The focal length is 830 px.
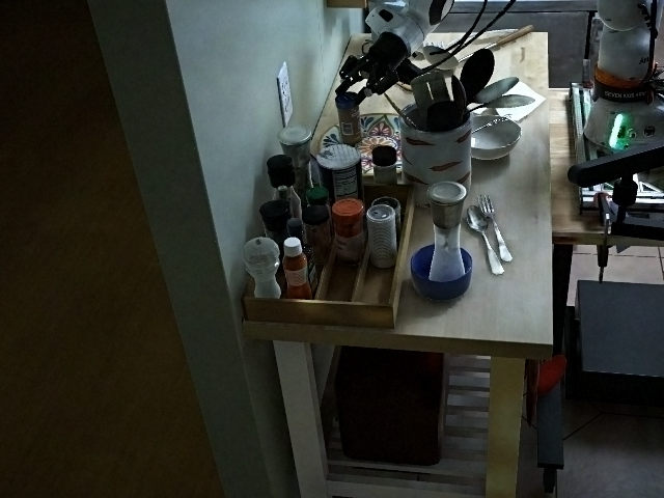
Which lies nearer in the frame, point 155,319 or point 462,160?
point 462,160

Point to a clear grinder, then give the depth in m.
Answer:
(260, 261), 1.386 m

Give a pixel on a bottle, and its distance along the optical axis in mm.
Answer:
(298,281), 1403 mm

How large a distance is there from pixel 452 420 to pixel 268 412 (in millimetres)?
489

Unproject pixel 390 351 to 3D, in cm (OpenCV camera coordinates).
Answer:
(12.6, 21.9, 178.6)

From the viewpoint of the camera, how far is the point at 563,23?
245.7 cm

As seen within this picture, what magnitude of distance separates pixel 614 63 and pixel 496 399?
73.6cm

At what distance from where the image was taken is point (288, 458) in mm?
1872

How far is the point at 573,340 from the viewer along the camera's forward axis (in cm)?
246.9

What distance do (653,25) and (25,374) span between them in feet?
7.03

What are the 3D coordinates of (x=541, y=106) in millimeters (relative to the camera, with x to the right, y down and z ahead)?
(490, -334, 1954)

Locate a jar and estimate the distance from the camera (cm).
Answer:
[352, 251], 151.7 cm

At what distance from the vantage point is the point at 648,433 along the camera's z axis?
7.593 ft

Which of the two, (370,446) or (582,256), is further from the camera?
(582,256)

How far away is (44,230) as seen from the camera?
3356mm

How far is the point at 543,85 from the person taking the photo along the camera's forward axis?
203.2 centimetres

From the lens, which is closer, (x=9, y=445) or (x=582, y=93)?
(x=582, y=93)

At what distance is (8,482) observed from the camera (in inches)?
93.65

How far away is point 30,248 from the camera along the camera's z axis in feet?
10.72

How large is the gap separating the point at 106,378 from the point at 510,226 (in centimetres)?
157.7
